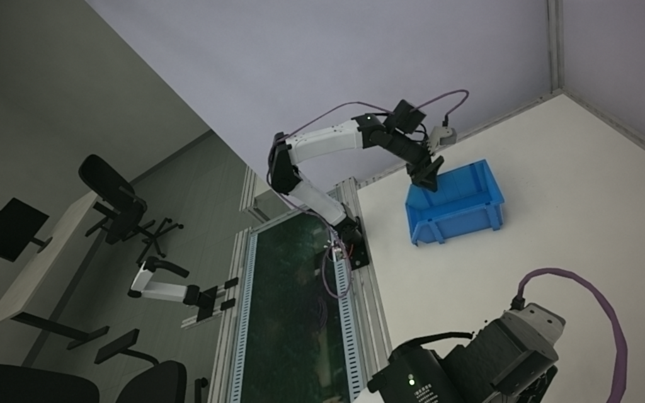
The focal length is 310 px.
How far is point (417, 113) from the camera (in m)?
0.732
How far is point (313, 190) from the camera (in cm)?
82.2
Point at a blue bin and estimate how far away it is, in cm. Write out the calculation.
Pixel: (463, 199)
Opposite edges: (407, 215), (500, 192)
Span in the image = √((500 - 407)² + (215 - 192)²) = 96 px
Actual span ≈ 25.8 cm
Depth = focal length × actual span / span in the image = 310 × 25.8 / 96 = 83.3 cm
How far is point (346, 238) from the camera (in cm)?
93.4
